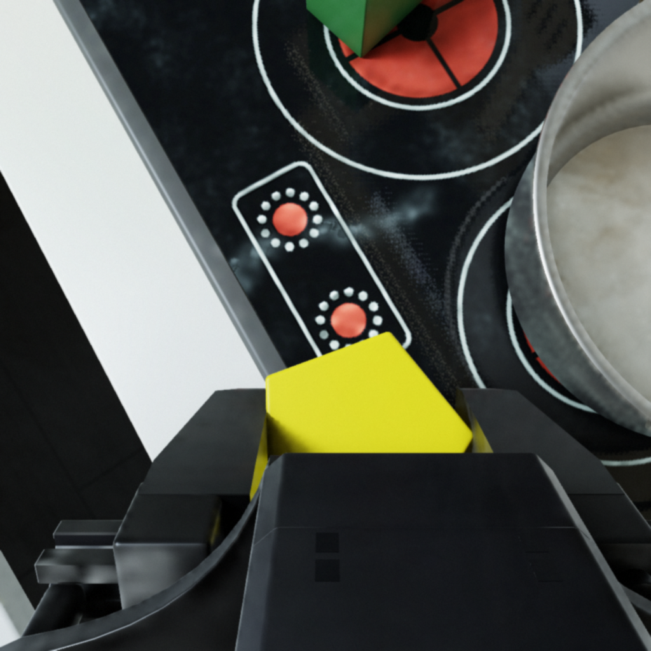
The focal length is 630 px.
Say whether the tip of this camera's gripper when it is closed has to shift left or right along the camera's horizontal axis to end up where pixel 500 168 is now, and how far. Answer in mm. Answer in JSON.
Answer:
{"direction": "right", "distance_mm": 48}

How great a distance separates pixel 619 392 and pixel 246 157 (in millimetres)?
129

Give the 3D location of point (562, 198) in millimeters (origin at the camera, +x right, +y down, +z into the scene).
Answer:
(74, -40, 196)

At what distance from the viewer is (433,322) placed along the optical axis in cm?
19.2

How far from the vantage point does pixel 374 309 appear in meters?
0.193

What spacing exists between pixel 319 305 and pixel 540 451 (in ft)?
0.334

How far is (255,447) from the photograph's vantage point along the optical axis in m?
0.103

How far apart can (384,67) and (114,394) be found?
2.076ft

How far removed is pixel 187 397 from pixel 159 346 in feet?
0.061

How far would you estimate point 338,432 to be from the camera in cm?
11.6

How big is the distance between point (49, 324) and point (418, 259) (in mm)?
676

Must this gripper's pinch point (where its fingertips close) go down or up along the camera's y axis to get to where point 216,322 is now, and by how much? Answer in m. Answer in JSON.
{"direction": "up", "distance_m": 0.023}

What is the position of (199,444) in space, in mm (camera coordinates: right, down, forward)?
(-21, 20, 104)

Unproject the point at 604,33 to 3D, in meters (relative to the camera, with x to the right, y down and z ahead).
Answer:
(0.066, -0.069, 0.148)

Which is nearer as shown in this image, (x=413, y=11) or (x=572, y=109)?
(x=572, y=109)

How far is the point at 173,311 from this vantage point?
197 mm

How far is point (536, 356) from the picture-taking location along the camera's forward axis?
0.191 m

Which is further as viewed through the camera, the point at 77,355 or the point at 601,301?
the point at 77,355

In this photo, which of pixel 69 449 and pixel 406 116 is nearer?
pixel 406 116

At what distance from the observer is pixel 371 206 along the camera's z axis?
0.198 metres

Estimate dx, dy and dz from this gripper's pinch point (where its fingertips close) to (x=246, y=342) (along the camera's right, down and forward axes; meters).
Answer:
(-0.032, -0.017, 0.055)

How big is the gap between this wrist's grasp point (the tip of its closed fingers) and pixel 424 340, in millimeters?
62

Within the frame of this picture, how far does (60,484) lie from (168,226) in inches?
24.93

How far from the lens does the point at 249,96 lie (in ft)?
0.667

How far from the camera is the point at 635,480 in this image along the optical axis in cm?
18.5

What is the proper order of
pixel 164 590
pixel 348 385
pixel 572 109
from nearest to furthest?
pixel 164 590, pixel 348 385, pixel 572 109

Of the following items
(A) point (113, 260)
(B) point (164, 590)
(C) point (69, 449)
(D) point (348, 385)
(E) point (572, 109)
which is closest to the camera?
(B) point (164, 590)
